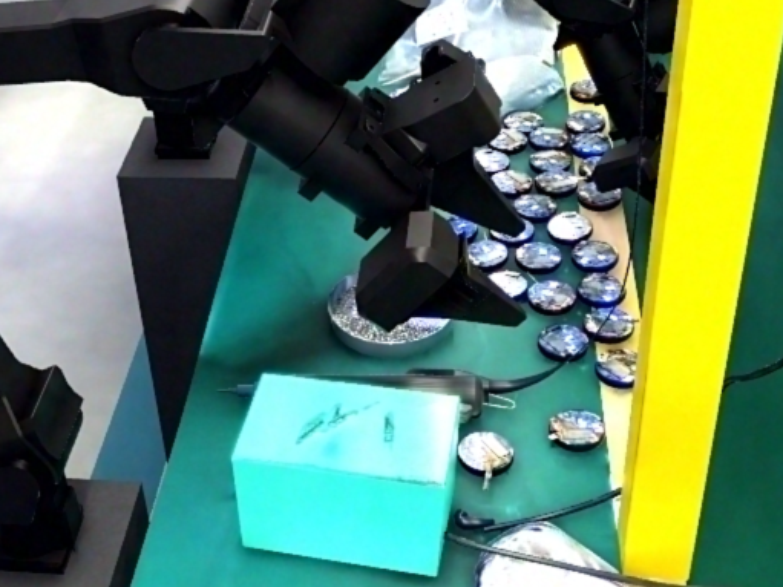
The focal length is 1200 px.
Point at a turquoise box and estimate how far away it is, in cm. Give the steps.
Pixel: (319, 448)
Endpoints: (234, 453), (453, 487)
Size in pixels = √((453 - 234)² + (487 - 453)²) = 222 px
Actual size ≈ 15.9 cm
Depth = focal length × actual size / size in pixels = 1200 × 15.9 / 222 = 85.9 cm
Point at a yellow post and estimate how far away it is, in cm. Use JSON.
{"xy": [710, 60], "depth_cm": 63.5}
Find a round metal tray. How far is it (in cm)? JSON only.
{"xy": [339, 299], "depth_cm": 115.7}
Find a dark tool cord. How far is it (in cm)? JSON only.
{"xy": [497, 388], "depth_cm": 101.8}
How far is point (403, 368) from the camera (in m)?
1.085
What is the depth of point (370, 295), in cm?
64.2
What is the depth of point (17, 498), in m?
0.857
